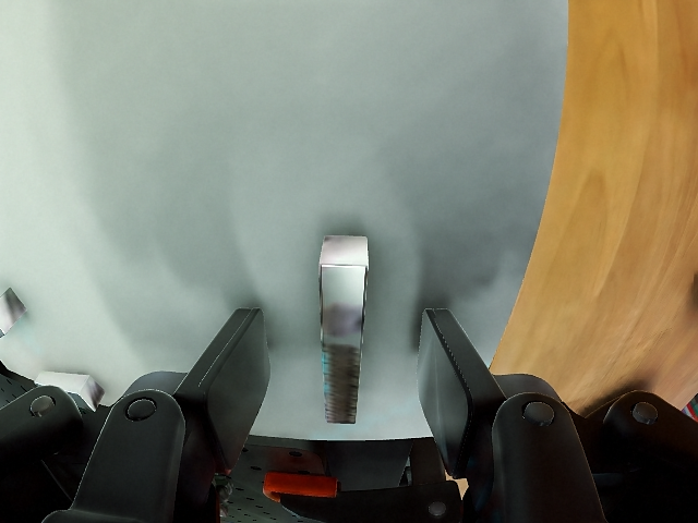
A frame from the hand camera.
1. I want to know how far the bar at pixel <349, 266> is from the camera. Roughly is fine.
That's 2 in.
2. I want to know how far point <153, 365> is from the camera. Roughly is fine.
That's 4 in.
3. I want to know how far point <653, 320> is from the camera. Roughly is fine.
That's 7 in.
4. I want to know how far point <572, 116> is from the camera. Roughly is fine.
That's 4 in.
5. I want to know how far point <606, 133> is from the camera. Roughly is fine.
That's 4 in.
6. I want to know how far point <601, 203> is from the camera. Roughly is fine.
That's 5 in.
